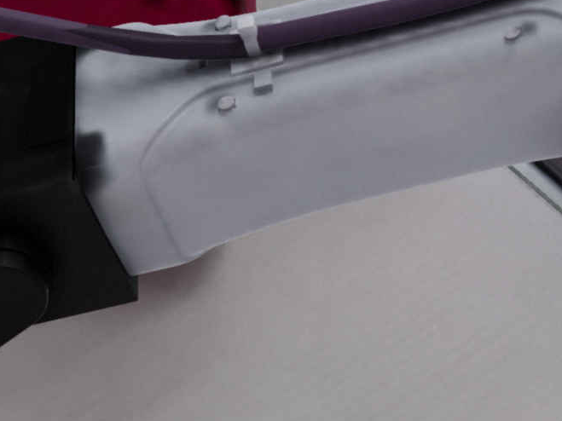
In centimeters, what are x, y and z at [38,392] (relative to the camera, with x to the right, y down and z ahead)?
(-9.7, 7.3, 119.0)

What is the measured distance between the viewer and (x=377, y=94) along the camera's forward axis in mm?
856

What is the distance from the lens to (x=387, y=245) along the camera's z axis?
4.103ft

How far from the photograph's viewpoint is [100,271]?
0.890 metres

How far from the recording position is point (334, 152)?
2.856 feet

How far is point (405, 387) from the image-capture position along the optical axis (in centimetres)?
119.9

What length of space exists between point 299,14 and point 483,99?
6.3 centimetres

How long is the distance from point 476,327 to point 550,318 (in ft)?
0.102

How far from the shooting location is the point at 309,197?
34.84 inches

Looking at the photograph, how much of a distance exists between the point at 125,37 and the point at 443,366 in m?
0.371

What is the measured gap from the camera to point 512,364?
3.966 ft

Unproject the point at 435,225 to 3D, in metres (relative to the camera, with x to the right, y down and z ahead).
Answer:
(0.065, 0.006, 1.259)

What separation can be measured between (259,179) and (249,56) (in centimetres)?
3.6

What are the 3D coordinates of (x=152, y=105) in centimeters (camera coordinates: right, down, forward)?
(-3.8, -3.1, 87.1)

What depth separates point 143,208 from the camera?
2.867 feet

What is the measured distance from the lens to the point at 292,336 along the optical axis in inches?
47.83
